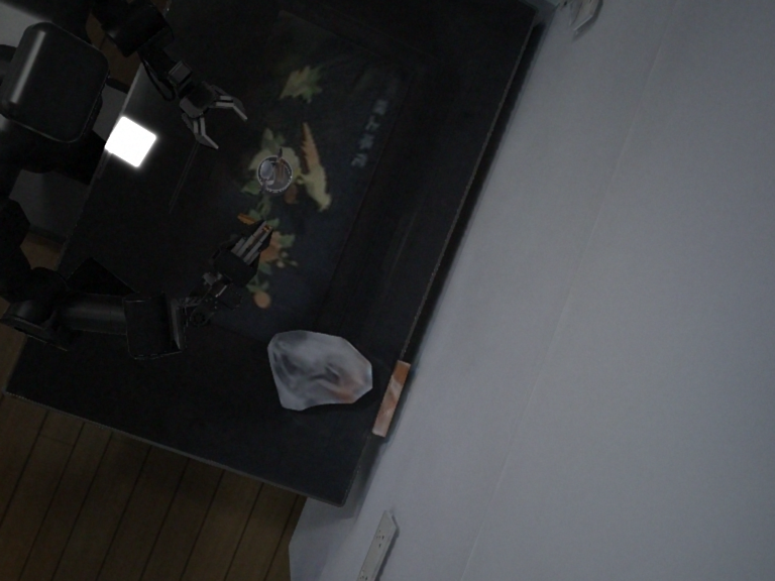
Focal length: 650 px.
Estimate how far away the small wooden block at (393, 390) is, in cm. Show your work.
True size ≈ 19.1 cm
Edges: (378, 434), (403, 362)
Apparent size = √((403 - 378)² + (434 - 362)²) = 76 px
Distance from the camera = focal length · true size / apparent size = 650 · 19.1 / 76 = 163.4 cm
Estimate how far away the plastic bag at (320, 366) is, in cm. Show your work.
True size ≈ 23.7 cm
Edges: (272, 373), (368, 360)
Apparent size = √((368 - 272)² + (373 - 360)²) = 97 px
Distance from the camera = focal length · true size / apparent size = 650 · 23.7 / 97 = 158.8 cm
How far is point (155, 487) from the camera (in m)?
2.352
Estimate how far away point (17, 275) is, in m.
1.197
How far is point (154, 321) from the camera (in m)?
1.207
